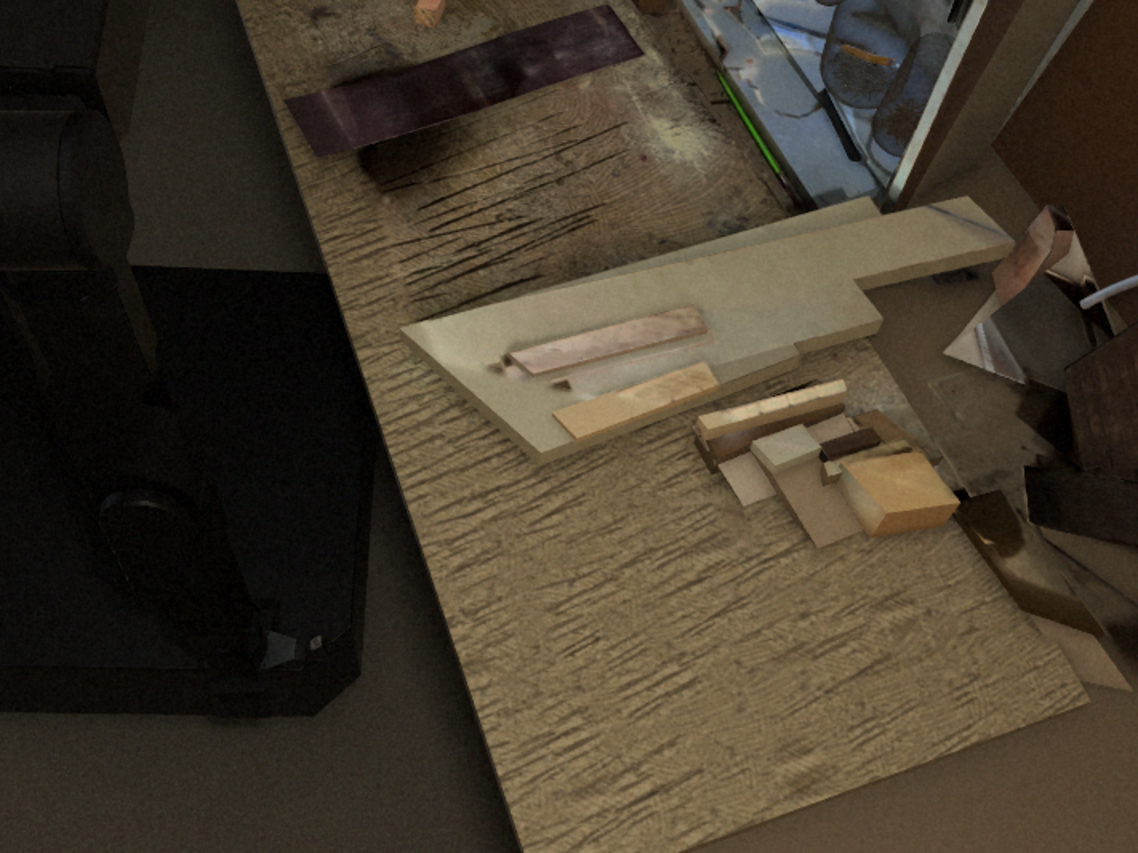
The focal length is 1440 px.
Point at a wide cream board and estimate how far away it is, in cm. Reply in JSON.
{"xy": [802, 312], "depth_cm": 148.4}
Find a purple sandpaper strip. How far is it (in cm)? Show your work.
Location: (580, 45)
Edge pixels: (300, 130), (628, 32)
Span in pixels = sqrt((628 - 300)^2 + (130 - 32)^2) = 342 px
Actual span ≈ 40.1 cm
Depth = focal length * actual span / span in pixels = 1440 * 40.1 / 342 = 168.8 cm
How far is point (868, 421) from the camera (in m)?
1.477
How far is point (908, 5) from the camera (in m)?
1.692
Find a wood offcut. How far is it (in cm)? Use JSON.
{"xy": [810, 495], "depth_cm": 142.5}
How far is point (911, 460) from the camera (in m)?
1.417
